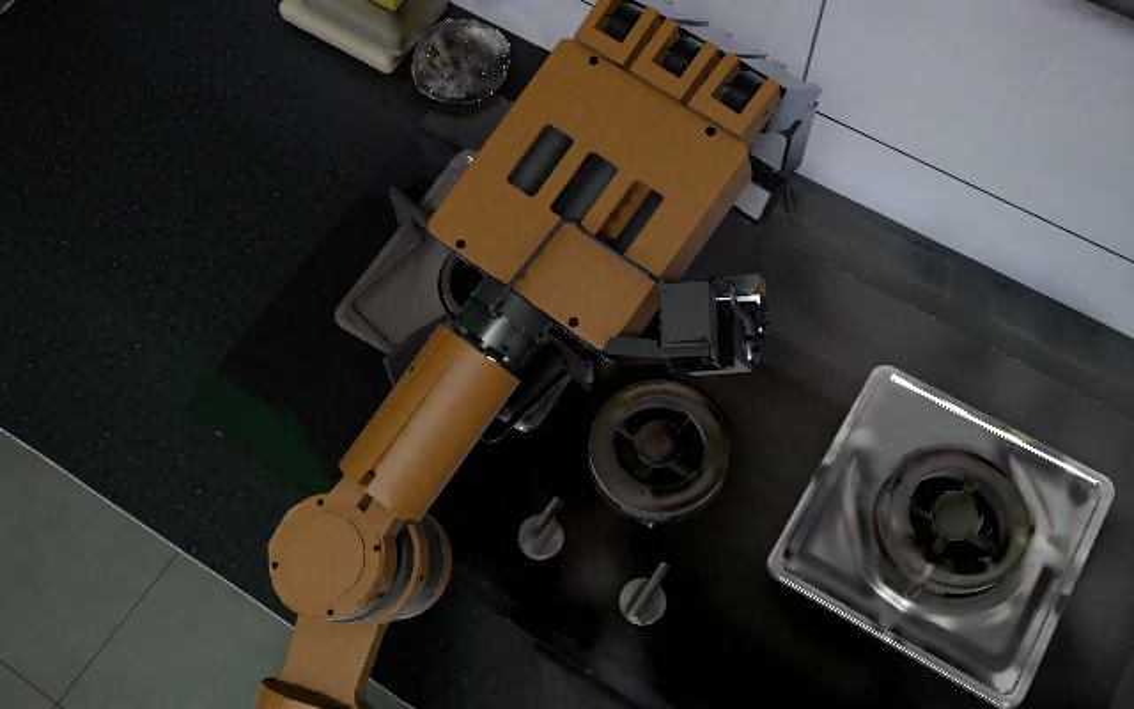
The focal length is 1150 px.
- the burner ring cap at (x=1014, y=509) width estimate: 0.107 meters.
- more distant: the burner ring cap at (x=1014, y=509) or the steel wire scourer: The steel wire scourer.
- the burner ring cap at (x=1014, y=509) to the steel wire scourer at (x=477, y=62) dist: 0.591 meters.
